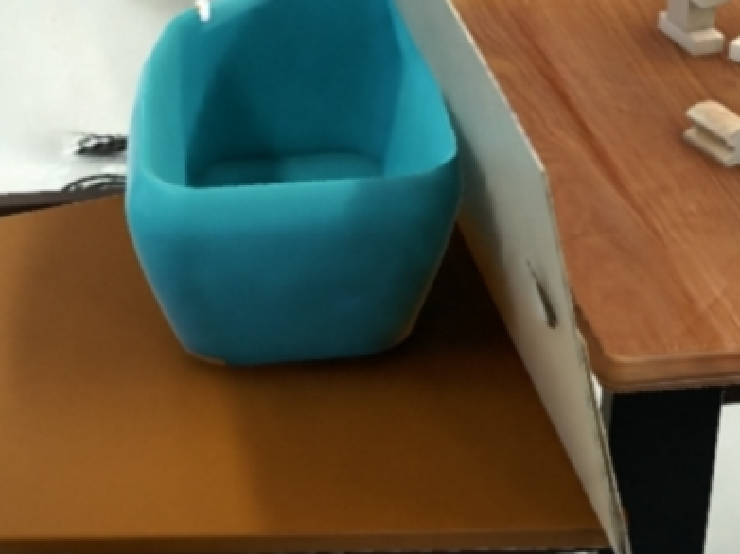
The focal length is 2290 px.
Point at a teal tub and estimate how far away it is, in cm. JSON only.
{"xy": [260, 171], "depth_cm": 195.8}
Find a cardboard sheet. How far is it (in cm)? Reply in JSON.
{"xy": [508, 171], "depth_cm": 149.6}
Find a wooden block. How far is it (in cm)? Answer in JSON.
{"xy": [735, 144], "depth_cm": 170.5}
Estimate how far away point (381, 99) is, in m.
1.98
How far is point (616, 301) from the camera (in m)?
1.53
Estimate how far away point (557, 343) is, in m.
1.49
